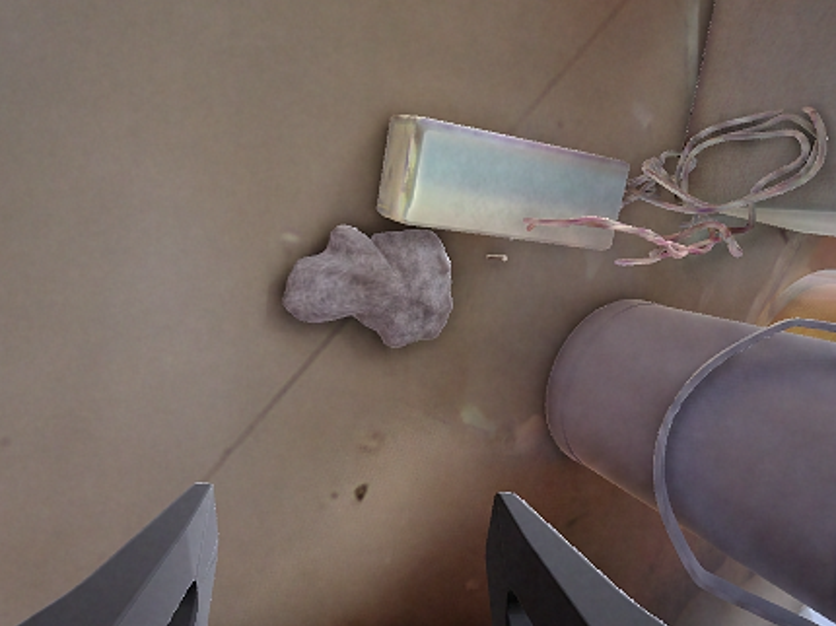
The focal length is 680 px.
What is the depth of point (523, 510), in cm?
9.8
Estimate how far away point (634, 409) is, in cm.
45.6
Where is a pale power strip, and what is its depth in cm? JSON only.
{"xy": [535, 187], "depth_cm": 43.5}
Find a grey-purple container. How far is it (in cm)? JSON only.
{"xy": [801, 455], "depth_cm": 35.7}
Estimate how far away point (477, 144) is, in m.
0.408
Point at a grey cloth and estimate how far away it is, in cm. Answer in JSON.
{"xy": [418, 273], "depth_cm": 42.6}
